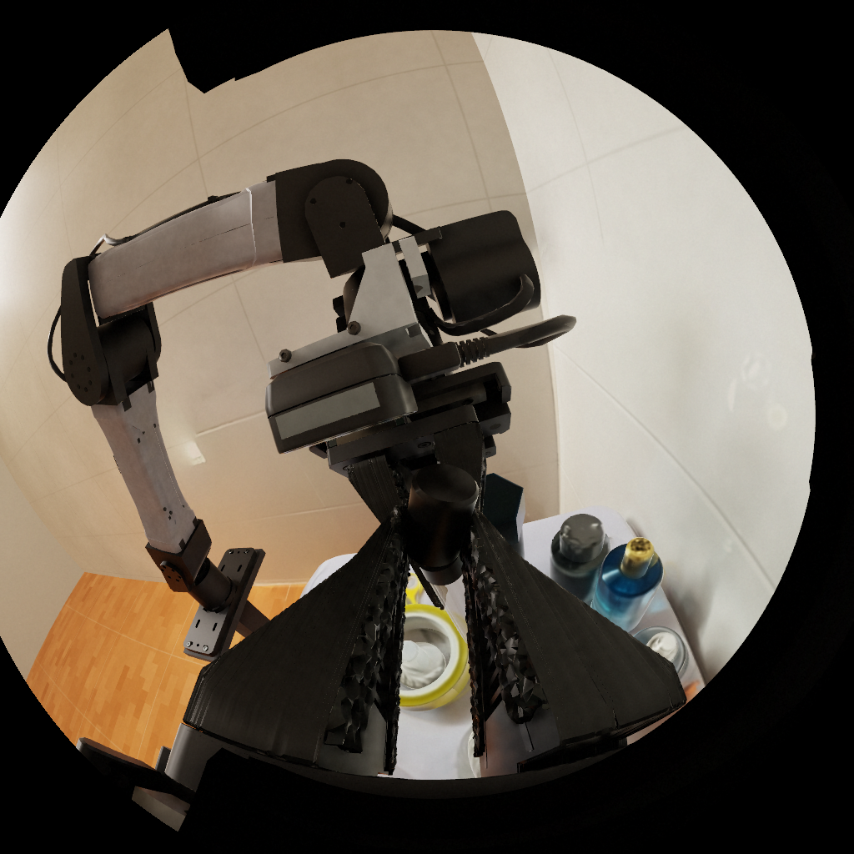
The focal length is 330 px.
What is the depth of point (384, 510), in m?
0.139
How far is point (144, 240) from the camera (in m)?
0.142
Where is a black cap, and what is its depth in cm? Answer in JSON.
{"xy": [444, 511], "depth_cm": 7.8}
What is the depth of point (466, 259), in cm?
17.8
